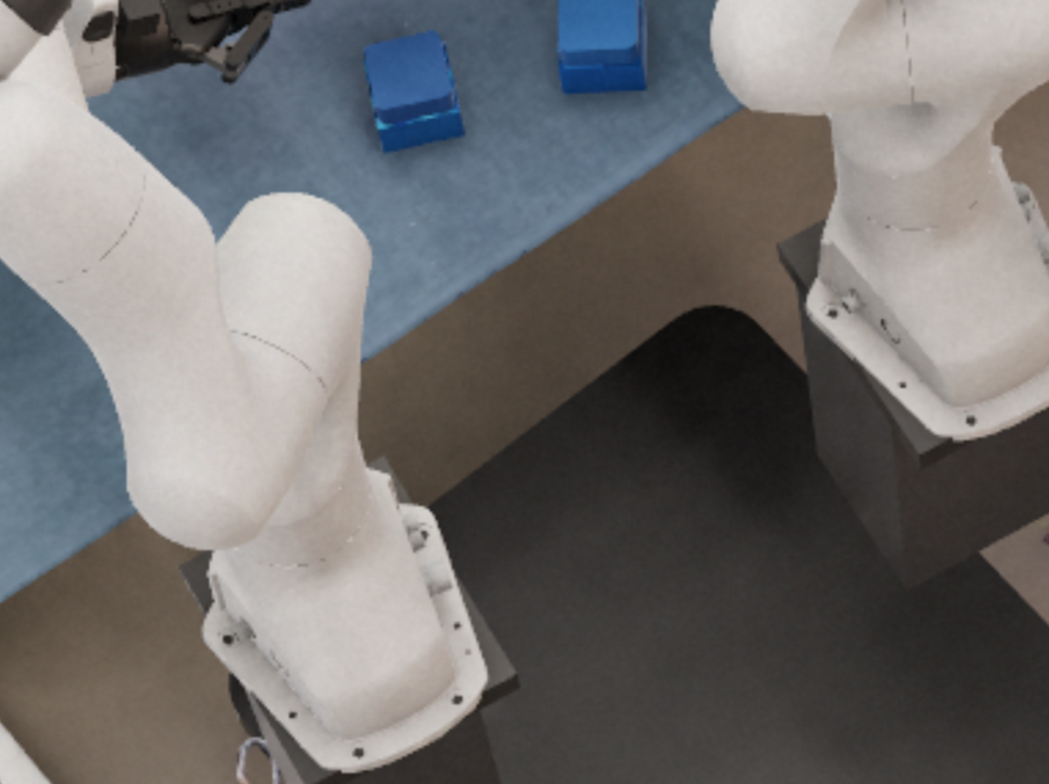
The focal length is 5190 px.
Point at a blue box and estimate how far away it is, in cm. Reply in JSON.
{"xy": [590, 9], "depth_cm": 388.1}
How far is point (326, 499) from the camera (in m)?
3.537
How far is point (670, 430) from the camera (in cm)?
440.5
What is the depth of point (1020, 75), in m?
3.468
